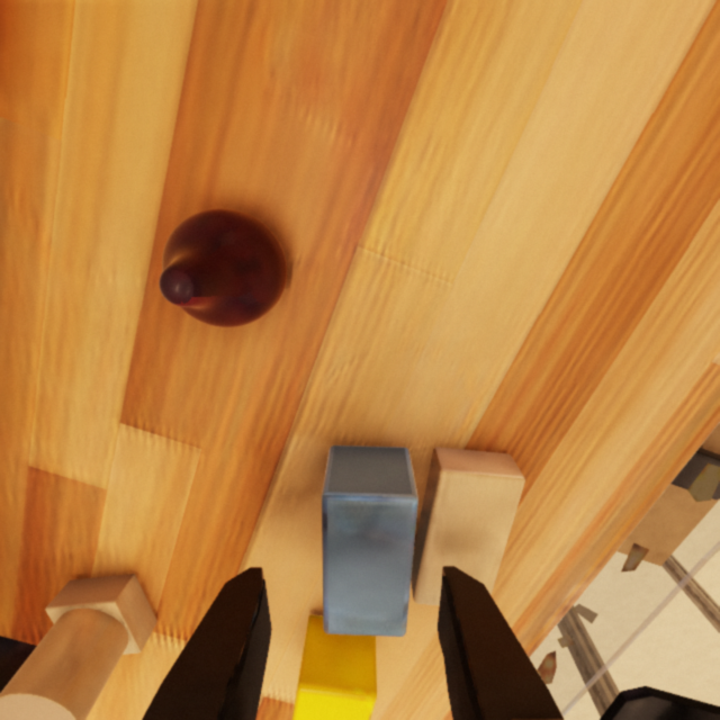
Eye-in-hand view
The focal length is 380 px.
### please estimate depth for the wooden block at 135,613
About 160 millimeters.

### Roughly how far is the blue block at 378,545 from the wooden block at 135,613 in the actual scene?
About 119 millimeters.

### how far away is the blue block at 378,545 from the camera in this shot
About 119 millimeters.

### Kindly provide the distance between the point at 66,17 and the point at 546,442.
About 190 millimeters.

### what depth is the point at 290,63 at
About 101 millimeters.

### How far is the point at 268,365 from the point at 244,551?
About 85 millimeters.

